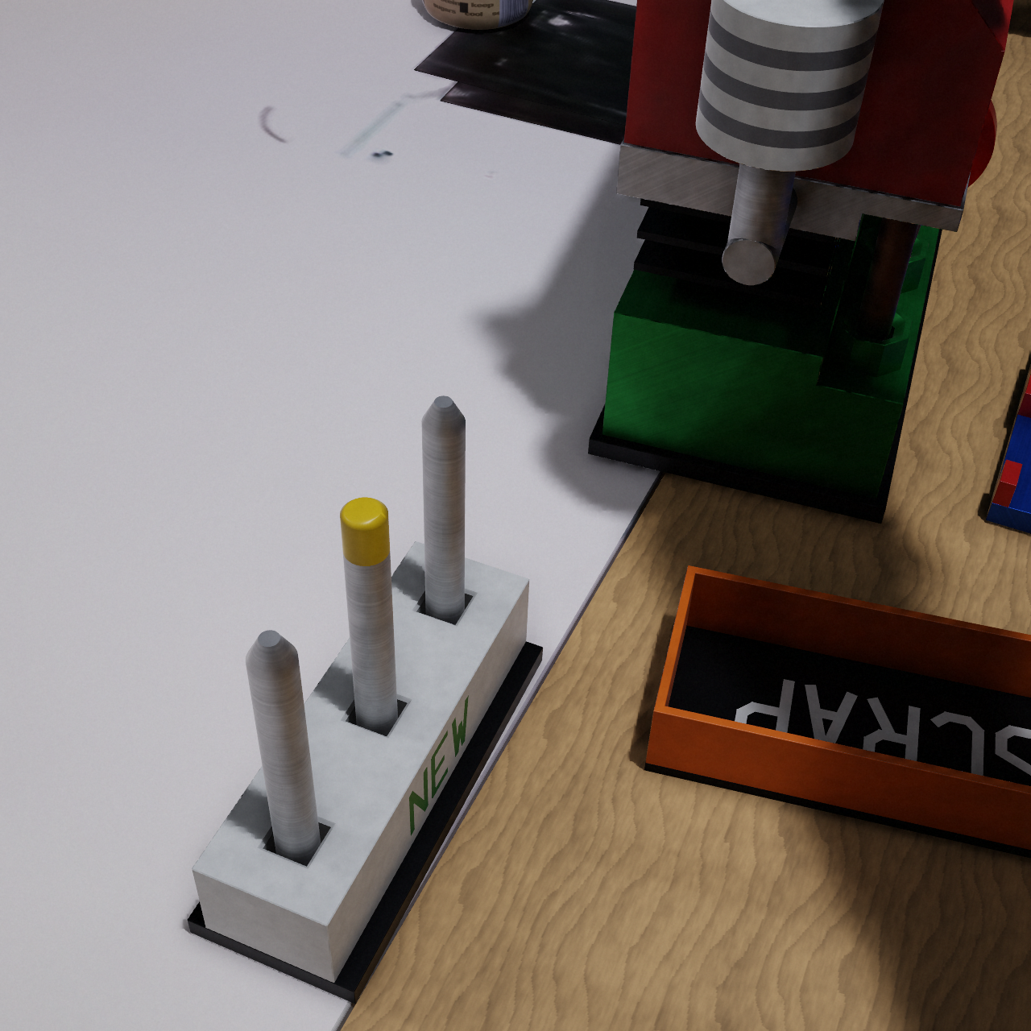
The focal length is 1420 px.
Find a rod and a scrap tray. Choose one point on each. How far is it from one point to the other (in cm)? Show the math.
Rod: pixel (441, 539), depth ~ 40.9 cm
Scrap tray: pixel (859, 741), depth ~ 44.4 cm
Difference across the image ~ 14.4 cm
Depth difference = 44.4 - 40.9 = 3.5 cm
Straight-line distance = sqrt(difference across the image**2 + depth difference**2) = sqrt(14.4**2 + 3.5**2) = 14.8 cm
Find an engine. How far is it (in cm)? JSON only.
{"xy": [729, 289], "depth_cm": 50.5}
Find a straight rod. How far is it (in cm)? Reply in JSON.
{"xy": [879, 290], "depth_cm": 48.0}
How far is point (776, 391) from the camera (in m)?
0.499
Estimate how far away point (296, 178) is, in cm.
68.0
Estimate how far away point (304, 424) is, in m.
0.552
